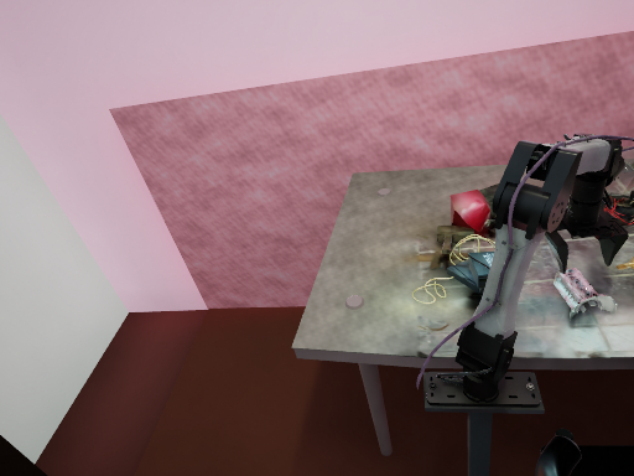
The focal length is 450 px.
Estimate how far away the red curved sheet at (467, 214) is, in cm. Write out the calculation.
True span ~ 11.1 cm
Edge pixels: (450, 214), (491, 214)
Apparent span = 491 - 450 = 41 px
Depth = focal length * true span / apparent span = 450 * 11.1 / 41 = 121.8 cm
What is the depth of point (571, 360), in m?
0.912
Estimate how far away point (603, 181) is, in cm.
86.0
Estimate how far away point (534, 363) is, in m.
0.937
